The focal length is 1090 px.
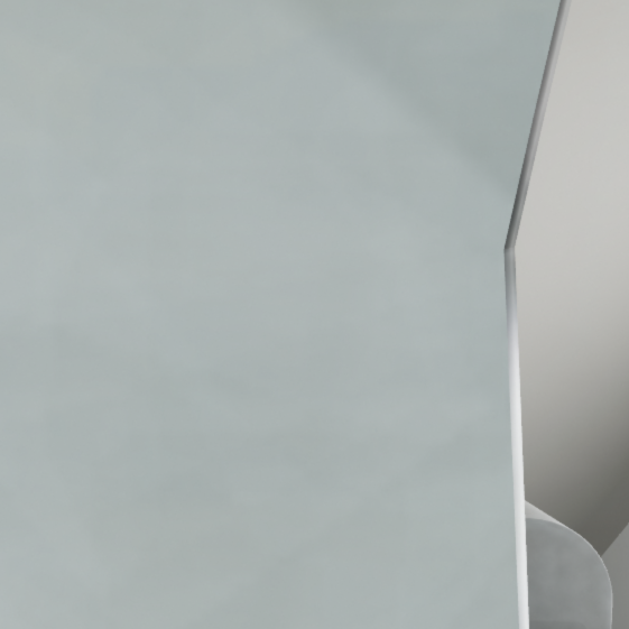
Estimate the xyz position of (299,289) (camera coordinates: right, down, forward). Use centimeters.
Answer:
(-0.1, -0.2, 9.1)

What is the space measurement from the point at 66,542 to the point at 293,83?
4.5 cm

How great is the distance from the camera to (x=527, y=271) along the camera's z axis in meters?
1.75

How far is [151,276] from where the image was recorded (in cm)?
9.0

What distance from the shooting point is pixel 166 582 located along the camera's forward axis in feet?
0.32

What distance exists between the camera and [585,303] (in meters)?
1.83

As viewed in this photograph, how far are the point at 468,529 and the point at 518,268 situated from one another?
1.67 meters

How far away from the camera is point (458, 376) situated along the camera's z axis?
9.4 centimetres

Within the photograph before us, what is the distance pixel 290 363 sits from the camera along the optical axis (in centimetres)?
9.3

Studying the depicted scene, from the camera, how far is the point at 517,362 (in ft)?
0.31

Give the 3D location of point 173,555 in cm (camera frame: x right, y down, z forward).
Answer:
(-1.3, 2.2, 9.7)

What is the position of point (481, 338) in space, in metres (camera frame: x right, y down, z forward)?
(0.014, 0.002, 0.093)

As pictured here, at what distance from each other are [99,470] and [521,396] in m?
1.92

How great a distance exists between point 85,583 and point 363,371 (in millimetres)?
32

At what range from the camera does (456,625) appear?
10.0cm

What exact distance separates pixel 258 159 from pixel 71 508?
35mm

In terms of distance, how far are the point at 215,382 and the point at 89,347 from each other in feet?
0.04

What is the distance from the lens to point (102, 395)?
0.09m
